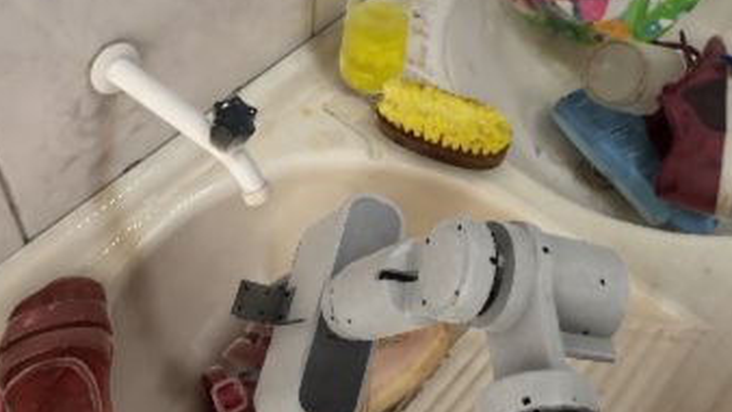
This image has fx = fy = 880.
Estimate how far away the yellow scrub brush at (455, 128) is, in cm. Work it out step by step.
Physical span ≈ 12.4 cm
Endpoints: (374, 103), (509, 145)
Apparent span = √((509 − 374)² + (145 − 103)²) = 141 px
Distance = focal length × physical span ÷ apparent span = 880 × 12.4 ÷ 141 = 77.4 cm
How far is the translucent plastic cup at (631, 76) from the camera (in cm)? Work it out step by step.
Physical span ≈ 9.5 cm
Endpoints: (582, 67), (670, 84)
Apparent span = √((670 − 582)² + (84 − 67)²) = 90 px
Distance = focal length × physical span ÷ apparent span = 880 × 9.5 ÷ 90 = 92.9 cm
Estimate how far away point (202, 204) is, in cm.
74.5
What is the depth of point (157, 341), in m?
0.745
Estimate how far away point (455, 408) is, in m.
0.715
